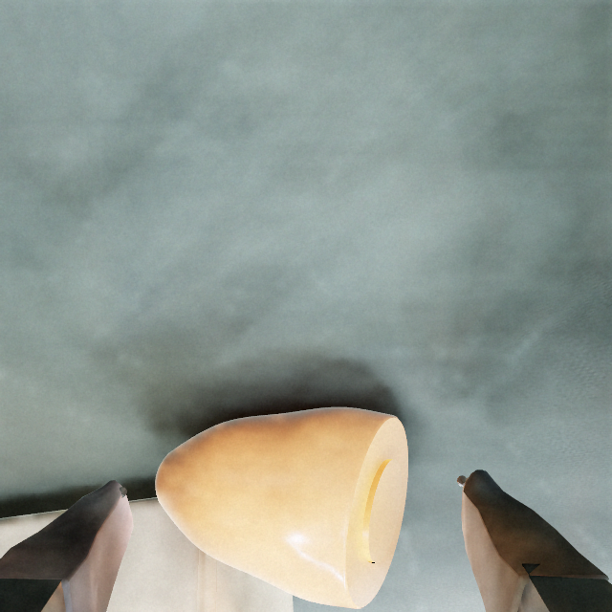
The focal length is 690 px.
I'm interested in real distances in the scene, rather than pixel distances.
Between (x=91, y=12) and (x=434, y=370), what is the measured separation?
86 mm

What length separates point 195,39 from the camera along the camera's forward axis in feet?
0.251

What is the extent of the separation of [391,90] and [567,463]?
115 millimetres

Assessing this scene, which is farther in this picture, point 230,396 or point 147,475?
point 147,475

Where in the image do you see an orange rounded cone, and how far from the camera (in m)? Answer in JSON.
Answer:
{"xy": [308, 541], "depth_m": 0.115}

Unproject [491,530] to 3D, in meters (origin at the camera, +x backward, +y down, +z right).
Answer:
(-0.113, 0.037, 0.030)

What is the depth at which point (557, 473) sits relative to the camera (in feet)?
0.552

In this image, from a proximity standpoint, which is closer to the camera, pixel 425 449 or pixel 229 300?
pixel 229 300

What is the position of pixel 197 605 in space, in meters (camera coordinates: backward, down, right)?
(-0.137, 0.060, -0.022)

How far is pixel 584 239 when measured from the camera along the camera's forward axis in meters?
0.104

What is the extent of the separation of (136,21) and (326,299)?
0.053 m

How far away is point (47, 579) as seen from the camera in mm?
104

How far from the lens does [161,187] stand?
0.304 feet

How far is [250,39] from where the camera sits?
77mm

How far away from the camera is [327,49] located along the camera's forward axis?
7.8 cm

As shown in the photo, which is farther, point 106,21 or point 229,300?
point 229,300

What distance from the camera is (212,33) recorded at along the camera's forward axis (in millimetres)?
76

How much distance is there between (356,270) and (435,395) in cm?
4.2
